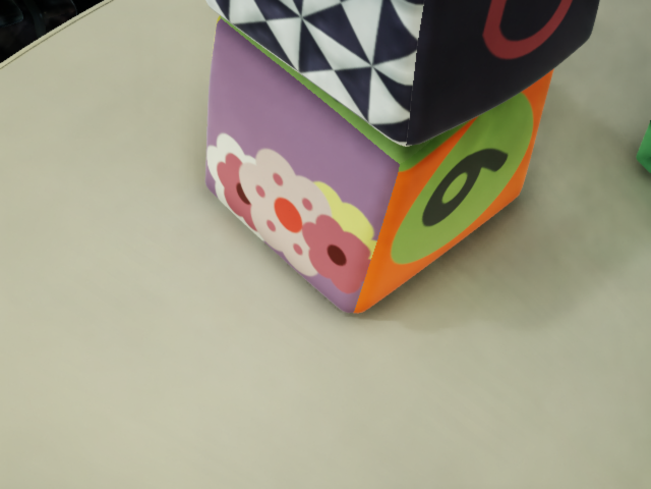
Camera-to-pixel [520, 112] range? Answer: roughly 53.3 cm
How far away does pixel [109, 75] sit from the point where this was shot? Answer: roughly 60.0 cm
Camera-to-pixel [473, 265] range? Answer: roughly 56.8 cm
Check whether the distance from the camera to pixel [121, 142] is below 100 cm. Write 1 for yes and 0 for no. Answer: 1
Pixel [391, 373] is less than 80 cm from camera, true? Write 1 for yes and 0 for no. Answer: 1
What's the length of the vector from pixel [38, 284] to pixel [473, 265]? Answer: roughly 13.9 cm
Estimate depth: pixel [38, 284]. Answer: roughly 54.2 cm
